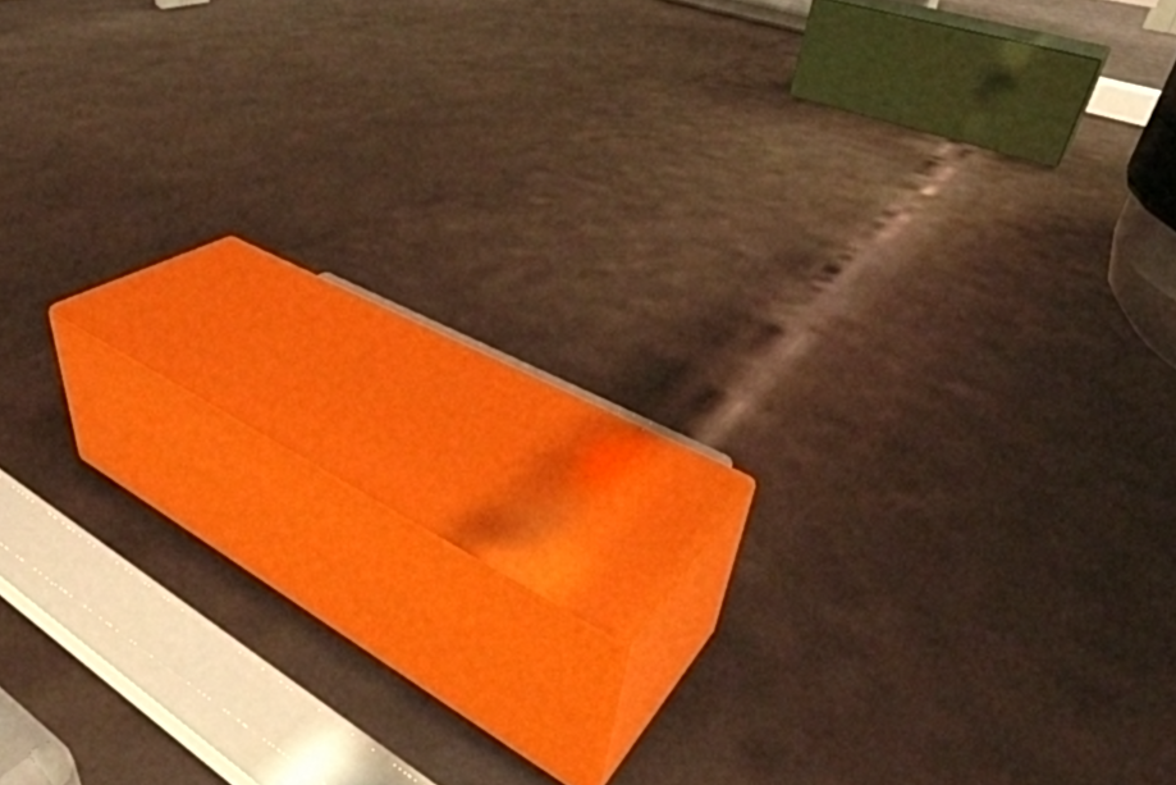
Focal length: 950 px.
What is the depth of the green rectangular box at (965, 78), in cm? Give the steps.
Physical size ≈ 24.1 cm
Endpoints: (802, 39), (1086, 108)
Apparent size = √((1086 - 802)² + (108 - 39)²) = 292 px
Depth = focal length · physical size / apparent size = 950 · 24.1 / 292 = 78.4 cm
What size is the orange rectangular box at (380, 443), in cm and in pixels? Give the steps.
Physical size ≈ 24.3 cm
Endpoints: (130, 275), (695, 656)
Apparent size = √((695 - 130)² + (656 - 275)²) = 681 px
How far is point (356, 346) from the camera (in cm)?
33.5
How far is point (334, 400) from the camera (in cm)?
30.7
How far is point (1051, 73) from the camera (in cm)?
76.6
